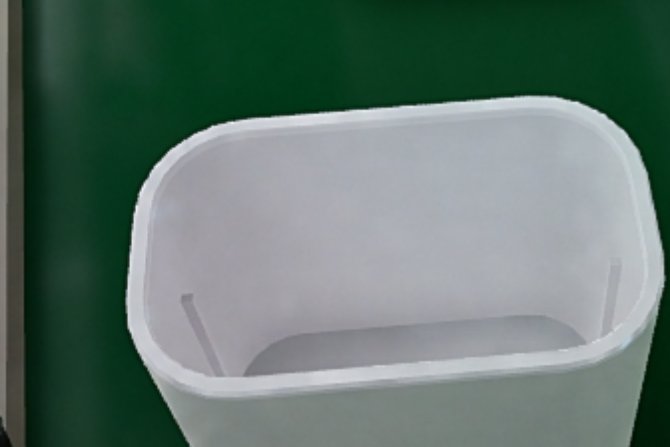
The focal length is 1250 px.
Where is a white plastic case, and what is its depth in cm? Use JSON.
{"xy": [328, 286], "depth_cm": 13.6}
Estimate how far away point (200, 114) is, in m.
0.167
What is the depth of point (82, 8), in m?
0.179
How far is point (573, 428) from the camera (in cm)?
10.9
